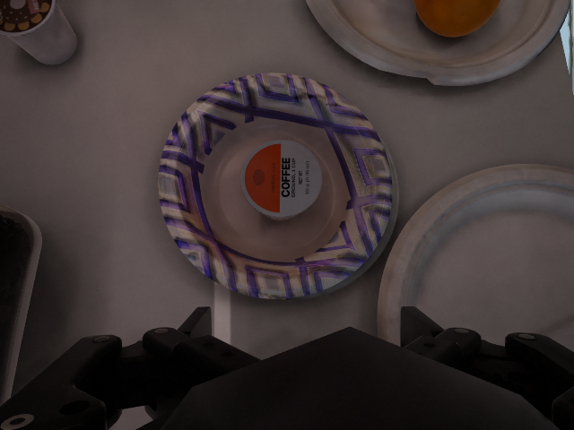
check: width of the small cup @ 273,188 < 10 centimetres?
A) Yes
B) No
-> A
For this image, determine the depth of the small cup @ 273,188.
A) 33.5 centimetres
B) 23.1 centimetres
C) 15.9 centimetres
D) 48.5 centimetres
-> B
